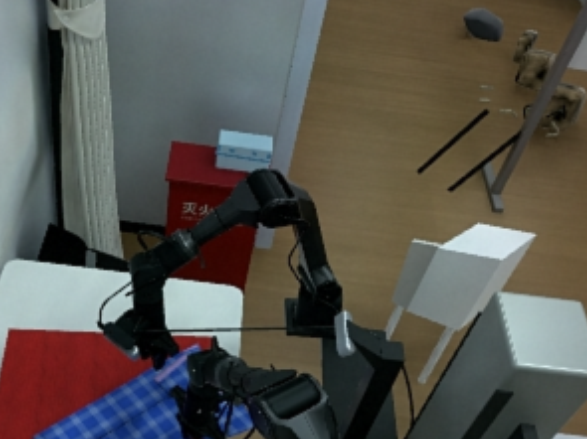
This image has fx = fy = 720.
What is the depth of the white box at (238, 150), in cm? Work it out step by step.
True size ≈ 17.6 cm
Endpoints: (217, 148), (270, 155)
Apparent size = √((270 - 217)² + (155 - 148)²) = 53 px
Depth = focal length × true size / apparent size = 720 × 17.6 / 53 = 239.1 cm
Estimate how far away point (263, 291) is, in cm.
285.1
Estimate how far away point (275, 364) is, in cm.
262.0
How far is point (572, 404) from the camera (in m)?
1.093
